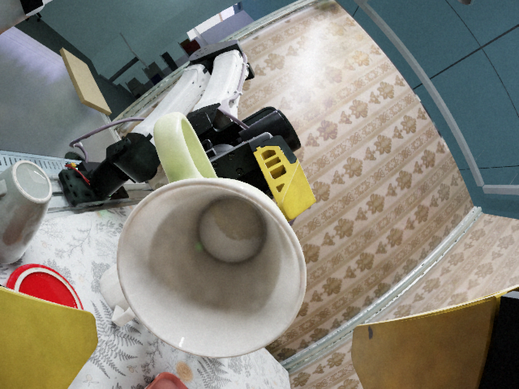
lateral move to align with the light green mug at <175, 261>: 3.9 centimeters to the left
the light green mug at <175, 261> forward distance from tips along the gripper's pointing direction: 7.6 centimeters
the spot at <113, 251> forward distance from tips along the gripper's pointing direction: 32.5 centimeters
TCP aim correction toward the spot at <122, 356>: 16.8 centimeters to the left / 13.6 centimeters down
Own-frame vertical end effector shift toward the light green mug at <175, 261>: up
